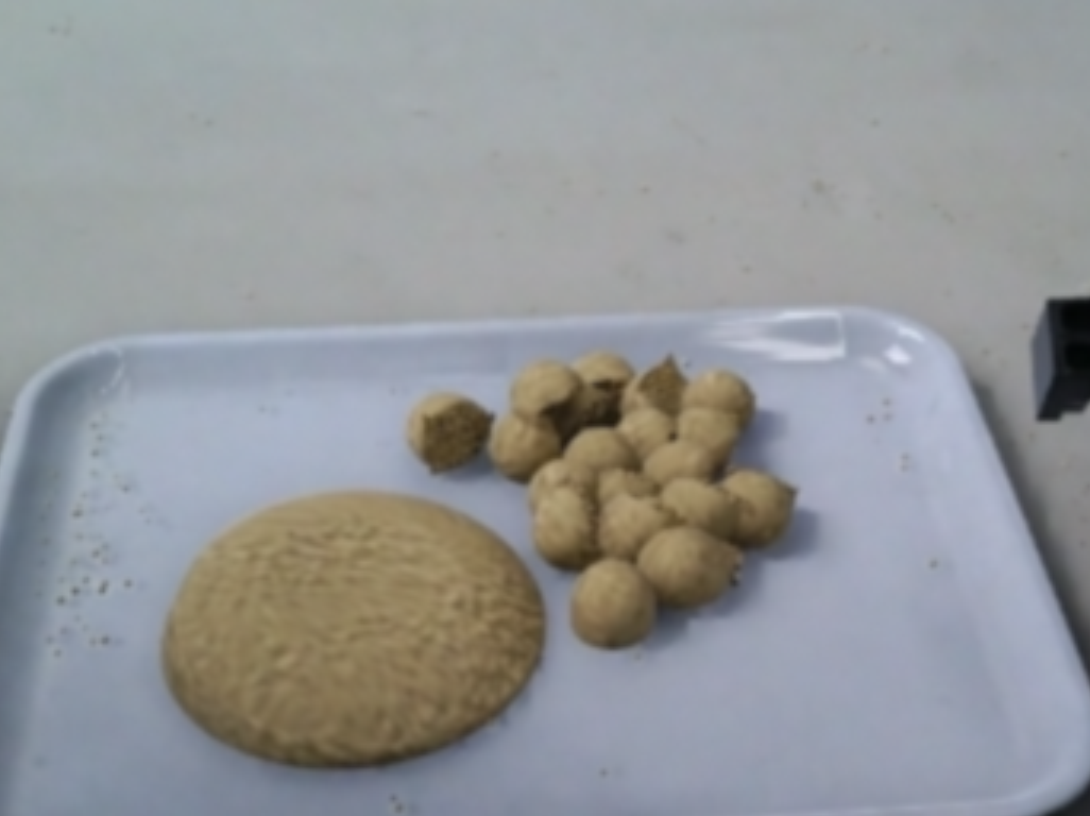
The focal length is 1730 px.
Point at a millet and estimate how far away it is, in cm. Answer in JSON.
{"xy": [342, 667], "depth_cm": 38.3}
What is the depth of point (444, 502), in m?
0.451
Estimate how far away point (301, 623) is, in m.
0.390
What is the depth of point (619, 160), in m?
0.591
